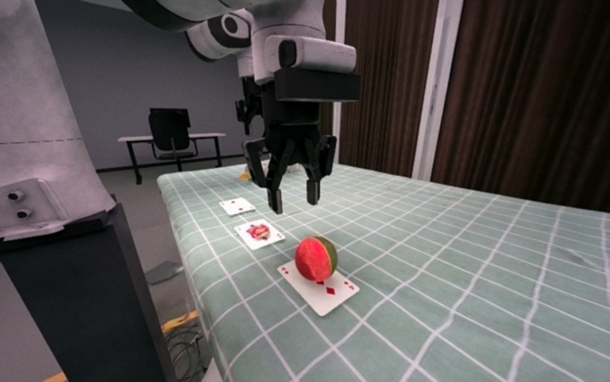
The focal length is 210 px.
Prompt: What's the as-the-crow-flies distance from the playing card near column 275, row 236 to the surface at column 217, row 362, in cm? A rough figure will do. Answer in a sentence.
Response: It comes to 17cm.

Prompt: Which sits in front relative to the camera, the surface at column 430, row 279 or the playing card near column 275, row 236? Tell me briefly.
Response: Should be the surface at column 430, row 279.

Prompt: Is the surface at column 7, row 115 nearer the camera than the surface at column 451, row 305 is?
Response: no

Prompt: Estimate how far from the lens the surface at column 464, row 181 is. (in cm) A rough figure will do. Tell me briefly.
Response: Roughly 65cm from the viewpoint.

